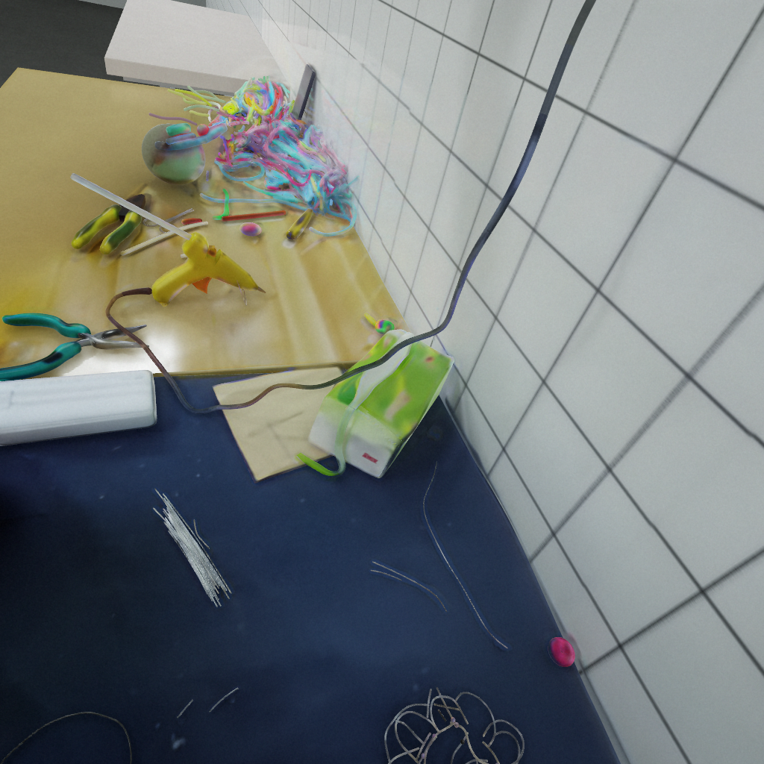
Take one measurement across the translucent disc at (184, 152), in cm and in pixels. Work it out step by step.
Physical span ≈ 10.9 cm
Opposite edges: (184, 123), (184, 184)
Apparent span = 184 - 123 = 61 px
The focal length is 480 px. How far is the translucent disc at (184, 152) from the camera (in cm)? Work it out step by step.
Distance = focal length · physical span / apparent span = 480 · 10.9 / 61 = 85.8 cm
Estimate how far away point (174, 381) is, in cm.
54.3
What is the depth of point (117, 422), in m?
0.477
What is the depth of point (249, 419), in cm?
53.4
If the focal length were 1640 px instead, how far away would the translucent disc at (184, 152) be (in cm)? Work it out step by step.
Distance = focal length · physical span / apparent span = 1640 · 10.9 / 61 = 293.0 cm
